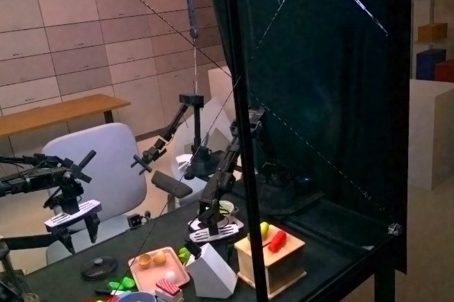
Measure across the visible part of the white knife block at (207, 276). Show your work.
True size ≈ 11.1 cm
Opposite edges: (195, 288), (225, 262)
Apparent size = √((225 - 195)² + (288 - 262)²) = 40 px
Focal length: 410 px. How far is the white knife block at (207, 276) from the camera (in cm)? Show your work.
Distance from the camera = focal length × true size / apparent size = 410 × 11.1 / 40 = 113.8 cm
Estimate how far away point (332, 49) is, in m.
1.374
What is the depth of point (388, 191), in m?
1.356
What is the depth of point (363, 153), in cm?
138.3
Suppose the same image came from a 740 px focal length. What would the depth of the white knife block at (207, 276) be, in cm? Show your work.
Distance from the camera = focal length × true size / apparent size = 740 × 11.1 / 40 = 205.3 cm
